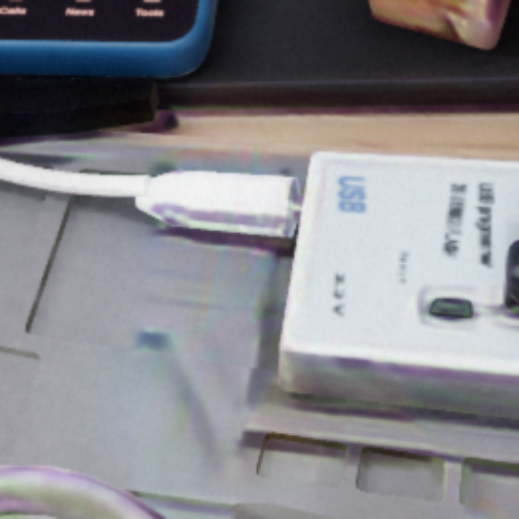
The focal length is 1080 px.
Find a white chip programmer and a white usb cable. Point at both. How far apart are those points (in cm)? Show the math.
White chip programmer: at (414, 275), depth ≈ 20.9 cm
White usb cable: at (110, 185), depth ≈ 24.3 cm
Difference across the image ≈ 6.3 cm
Depth difference = 24.3 - 20.9 = 3.4 cm
Total distance = √(difference across the image² + depth difference²) = √(6.3² + 3.4²) = 7.2 cm
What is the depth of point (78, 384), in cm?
22.8
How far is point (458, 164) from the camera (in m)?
0.221
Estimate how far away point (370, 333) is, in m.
0.204
